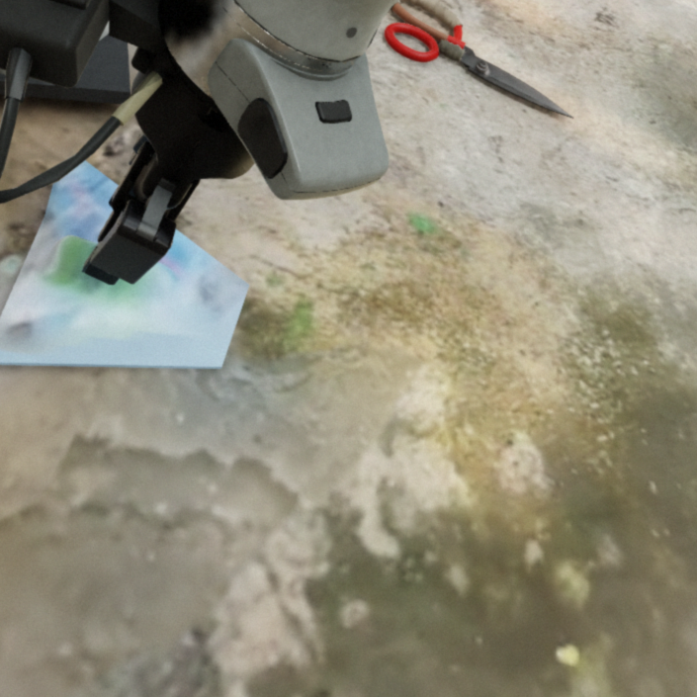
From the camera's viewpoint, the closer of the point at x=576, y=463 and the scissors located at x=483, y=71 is the point at x=576, y=463.
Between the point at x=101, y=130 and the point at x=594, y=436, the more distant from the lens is the point at x=594, y=436.
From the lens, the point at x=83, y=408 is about 18.7in away.
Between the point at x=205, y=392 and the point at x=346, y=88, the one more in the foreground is the point at x=346, y=88.
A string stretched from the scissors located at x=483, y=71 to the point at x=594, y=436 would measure 14.9in.
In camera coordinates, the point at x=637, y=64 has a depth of 33.7in.
